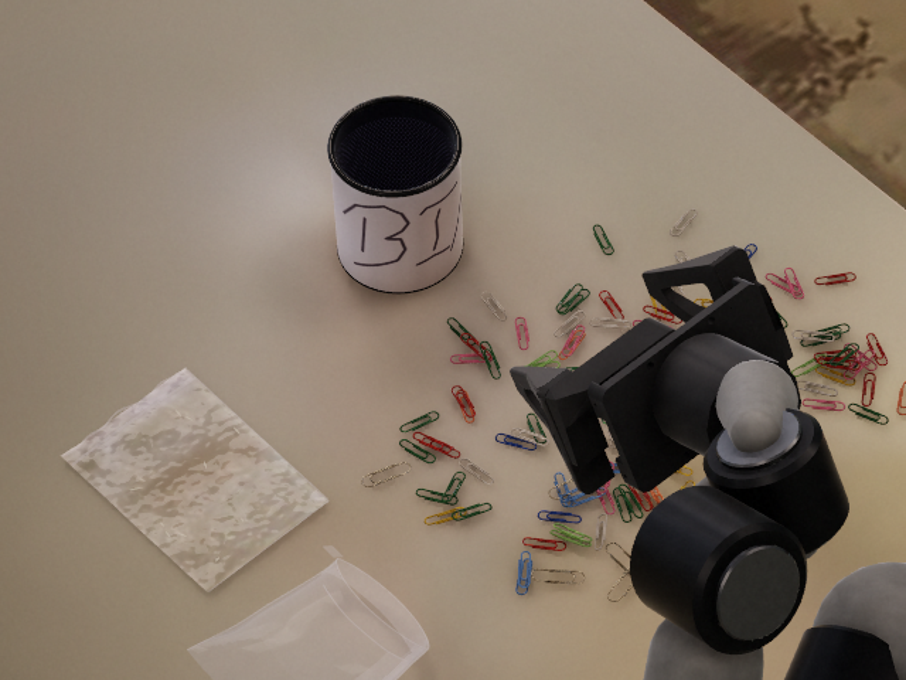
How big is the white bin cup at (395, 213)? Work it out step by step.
Real span ≈ 12.9 cm
Edge pixels: (392, 95), (398, 294)
Apparent span = sqrt((398 - 392)^2 + (294 - 95)^2) = 199 px
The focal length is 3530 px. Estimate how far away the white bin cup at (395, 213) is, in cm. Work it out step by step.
Distance from the camera = focal length * real span / apparent span = 3530 * 12.9 / 199 = 228.8 cm
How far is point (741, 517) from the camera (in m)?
1.59
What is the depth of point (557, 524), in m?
2.16
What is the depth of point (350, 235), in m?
2.25
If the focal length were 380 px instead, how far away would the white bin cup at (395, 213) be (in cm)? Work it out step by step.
Distance from the camera = focal length * real span / apparent span = 380 * 12.9 / 199 = 24.6 cm
